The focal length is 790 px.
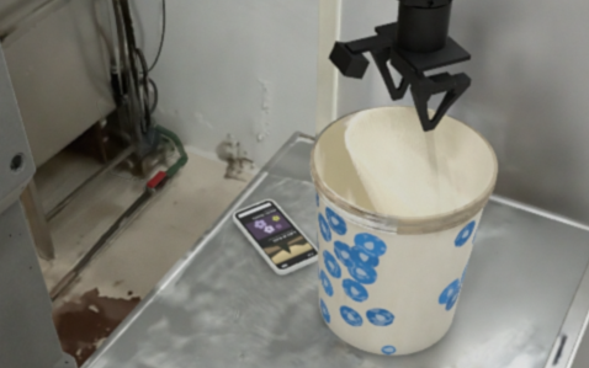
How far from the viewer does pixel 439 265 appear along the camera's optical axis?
1.000 metres

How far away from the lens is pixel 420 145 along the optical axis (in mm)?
1123

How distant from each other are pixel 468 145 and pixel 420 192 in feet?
0.418

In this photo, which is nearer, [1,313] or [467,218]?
[467,218]

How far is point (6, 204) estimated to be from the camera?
115.0 centimetres

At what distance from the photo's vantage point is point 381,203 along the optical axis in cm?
119.7

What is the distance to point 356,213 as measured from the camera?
37.34 inches

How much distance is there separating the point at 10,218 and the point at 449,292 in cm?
66.2

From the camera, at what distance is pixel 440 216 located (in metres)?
0.929

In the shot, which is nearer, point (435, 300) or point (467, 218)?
point (467, 218)

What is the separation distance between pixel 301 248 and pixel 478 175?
0.331 meters

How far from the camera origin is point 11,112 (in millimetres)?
1043

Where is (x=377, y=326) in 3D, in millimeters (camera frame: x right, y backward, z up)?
(113, -1075, -194)

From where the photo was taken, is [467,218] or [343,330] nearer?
[467,218]

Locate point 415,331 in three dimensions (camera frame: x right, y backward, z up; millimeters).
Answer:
(165, -1084, -202)

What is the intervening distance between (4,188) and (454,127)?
620 millimetres

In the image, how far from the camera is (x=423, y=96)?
888 millimetres
